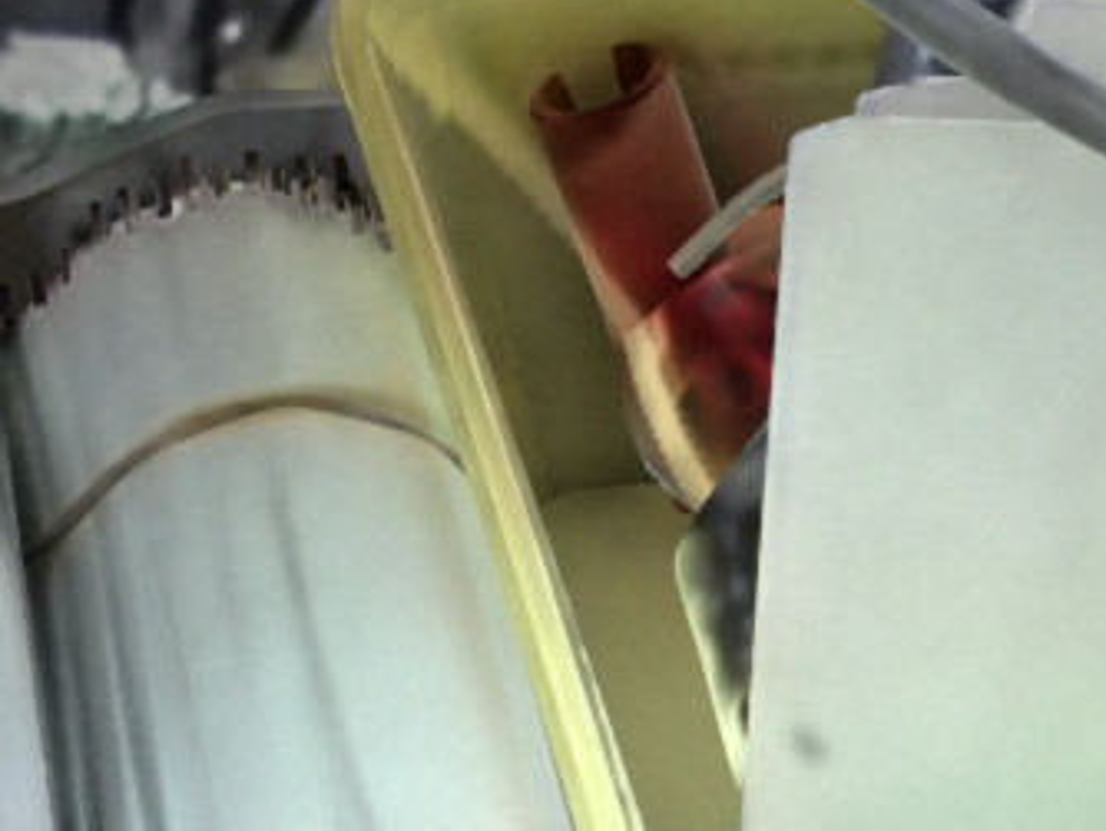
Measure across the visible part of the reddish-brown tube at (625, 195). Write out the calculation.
Actual size: about 1.6 cm
Edges: (566, 217), (705, 166)
Apparent size = sqrt((705 - 566)^2 + (217 - 166)^2) = 148 px
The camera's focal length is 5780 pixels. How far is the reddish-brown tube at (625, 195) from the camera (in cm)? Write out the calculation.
Depth = focal length * actual size / apparent size = 5780 * 1.6 / 148 = 62.5 cm
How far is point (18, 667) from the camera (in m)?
0.581
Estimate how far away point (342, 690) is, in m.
0.566
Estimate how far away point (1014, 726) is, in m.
0.529
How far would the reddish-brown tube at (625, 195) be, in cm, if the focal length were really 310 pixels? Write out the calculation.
Depth = focal length * actual size / apparent size = 310 * 1.6 / 148 = 3.4 cm
